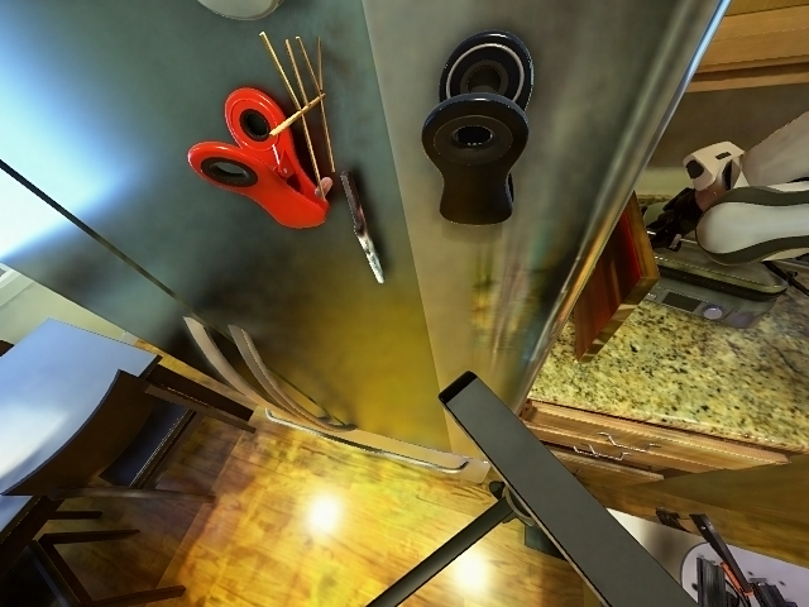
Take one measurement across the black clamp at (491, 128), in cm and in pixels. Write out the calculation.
True size ≈ 3.1 cm
Opposite edges: (428, 115), (528, 137)
Size in the image = √((528 − 428)² + (137 − 115)²) = 102 px
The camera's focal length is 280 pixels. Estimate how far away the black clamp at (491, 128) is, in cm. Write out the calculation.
Distance = focal length × true size / size in the image = 280 × 3.1 / 102 = 8.5 cm
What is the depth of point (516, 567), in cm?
111.8
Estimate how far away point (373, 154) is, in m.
0.140
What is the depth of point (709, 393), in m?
0.592
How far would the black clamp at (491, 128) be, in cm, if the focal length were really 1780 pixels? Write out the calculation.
Distance = focal length × true size / size in the image = 1780 × 3.1 / 102 = 54.1 cm
